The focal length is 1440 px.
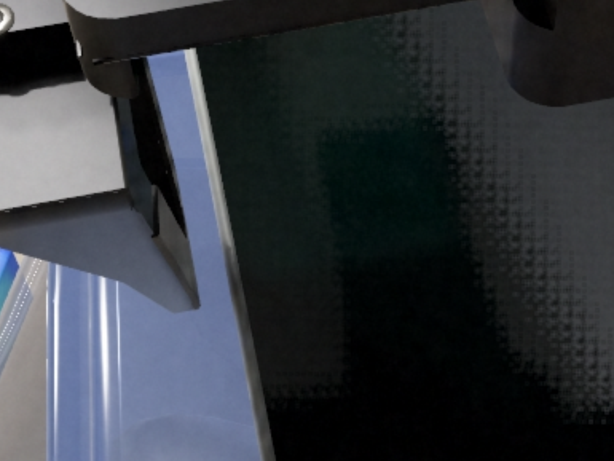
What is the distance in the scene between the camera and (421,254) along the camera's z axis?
0.238 meters

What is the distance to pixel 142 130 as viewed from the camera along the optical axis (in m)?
0.226

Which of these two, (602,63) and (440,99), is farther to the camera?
(440,99)

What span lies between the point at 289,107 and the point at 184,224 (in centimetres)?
4.0

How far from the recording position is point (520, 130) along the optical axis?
25.6 cm

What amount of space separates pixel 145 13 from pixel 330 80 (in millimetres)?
124

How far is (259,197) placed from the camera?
25.0cm

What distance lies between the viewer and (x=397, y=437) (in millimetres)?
212

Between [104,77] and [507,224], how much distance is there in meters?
0.102

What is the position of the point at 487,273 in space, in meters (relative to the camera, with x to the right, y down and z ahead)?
(0.029, 0.007, 0.233)

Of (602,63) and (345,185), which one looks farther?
(345,185)

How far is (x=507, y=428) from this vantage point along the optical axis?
8.35 inches

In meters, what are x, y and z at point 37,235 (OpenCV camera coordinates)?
(-0.032, 0.001, 0.175)

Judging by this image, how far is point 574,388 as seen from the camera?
8.50 inches

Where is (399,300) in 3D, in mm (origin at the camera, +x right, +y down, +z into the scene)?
(15, 11, 231)

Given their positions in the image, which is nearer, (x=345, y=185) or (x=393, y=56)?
(x=345, y=185)

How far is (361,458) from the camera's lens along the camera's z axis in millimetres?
210

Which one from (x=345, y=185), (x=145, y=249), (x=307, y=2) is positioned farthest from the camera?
(x=345, y=185)

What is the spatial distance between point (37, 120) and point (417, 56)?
11.3cm

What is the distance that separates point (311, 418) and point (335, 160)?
0.056 meters

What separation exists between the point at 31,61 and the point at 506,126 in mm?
104

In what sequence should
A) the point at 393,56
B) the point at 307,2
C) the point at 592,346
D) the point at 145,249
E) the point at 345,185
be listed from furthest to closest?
the point at 393,56 → the point at 345,185 → the point at 592,346 → the point at 145,249 → the point at 307,2

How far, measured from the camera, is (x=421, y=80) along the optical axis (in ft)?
0.877
